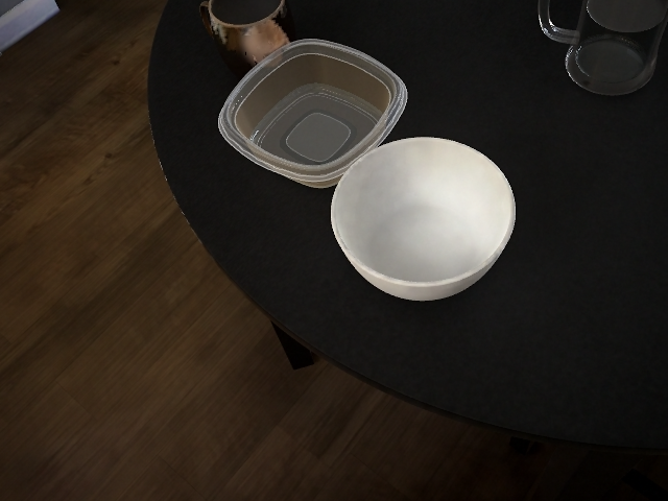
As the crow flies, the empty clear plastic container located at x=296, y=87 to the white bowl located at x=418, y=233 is 0.25 m.
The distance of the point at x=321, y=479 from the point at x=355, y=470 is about 0.07 m.
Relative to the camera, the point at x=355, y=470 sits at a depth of 1.30 m.
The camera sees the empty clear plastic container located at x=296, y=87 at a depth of 0.80 m.
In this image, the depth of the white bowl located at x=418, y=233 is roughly 0.67 m.
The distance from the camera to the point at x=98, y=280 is 1.60 m.
